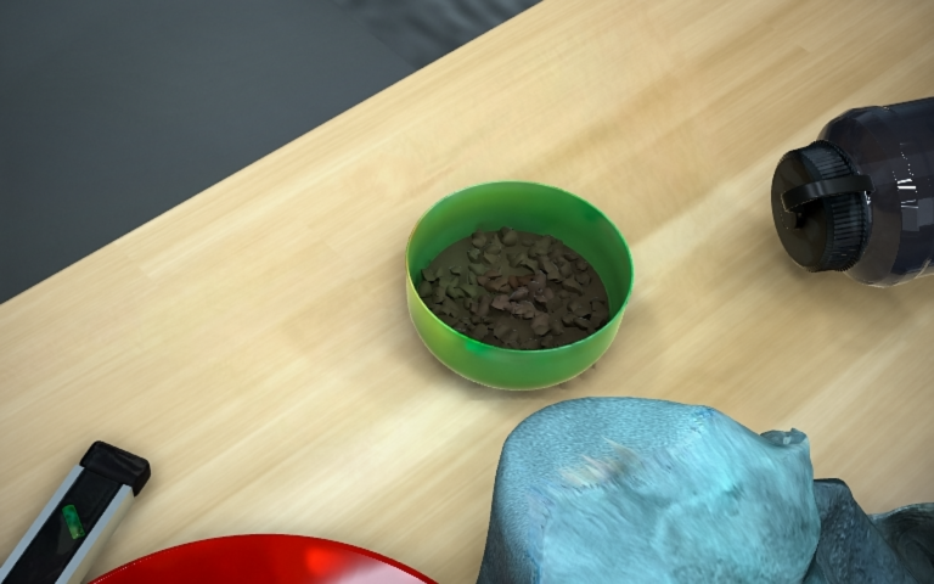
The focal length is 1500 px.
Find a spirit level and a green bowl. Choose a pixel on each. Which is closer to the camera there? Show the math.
Spirit level: pixel (49, 554), depth: about 69.0 cm
Green bowl: pixel (476, 365), depth: about 76.0 cm
Depths: 69.0 < 76.0
Answer: spirit level
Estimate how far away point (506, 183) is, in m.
0.820
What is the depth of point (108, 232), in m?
2.112
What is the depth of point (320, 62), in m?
2.382
